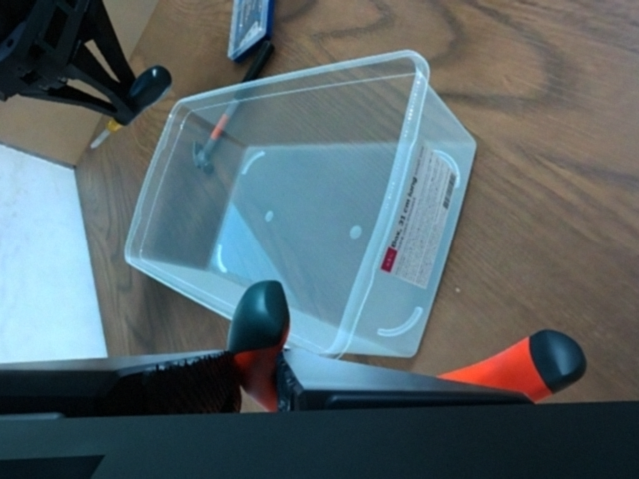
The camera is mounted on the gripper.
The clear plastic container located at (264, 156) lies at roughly forty-nine centimetres from the camera.
